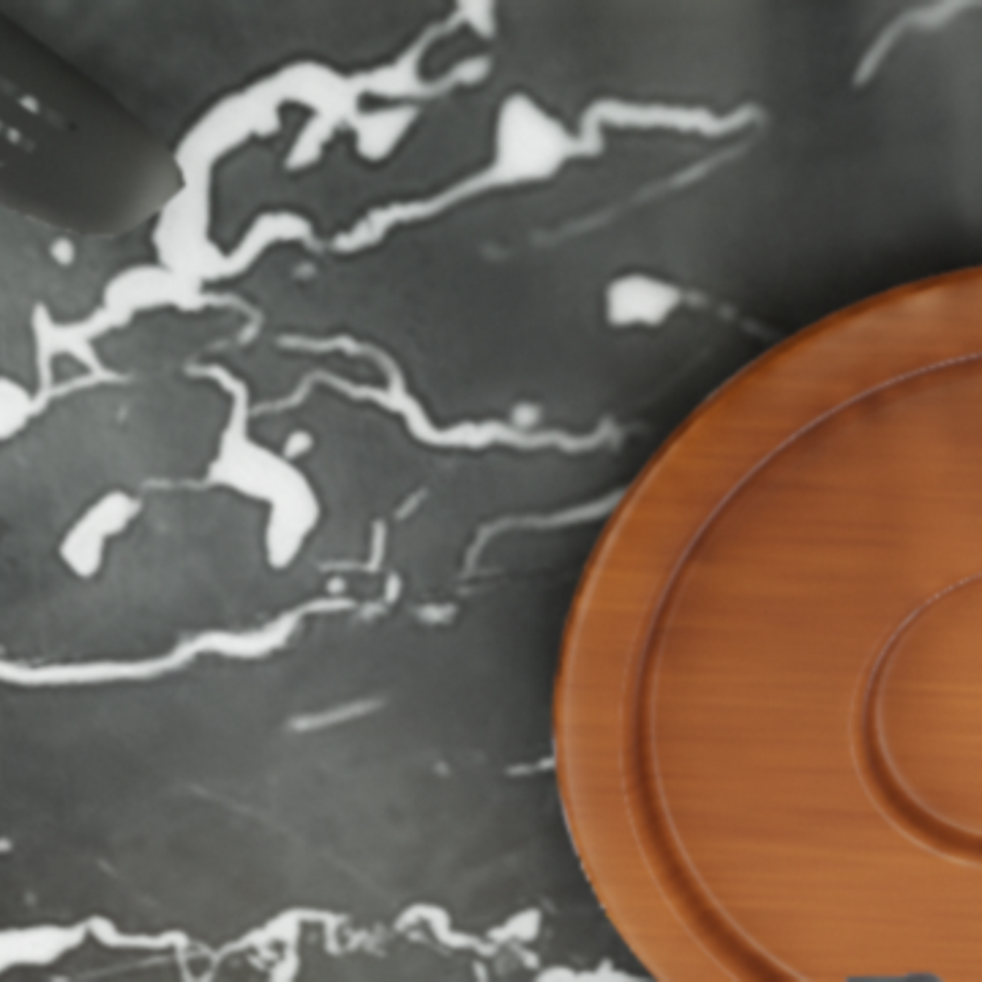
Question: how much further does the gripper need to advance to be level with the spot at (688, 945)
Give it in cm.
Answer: 4.4 centimetres

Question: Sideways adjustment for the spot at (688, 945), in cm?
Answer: right by 0.4 centimetres

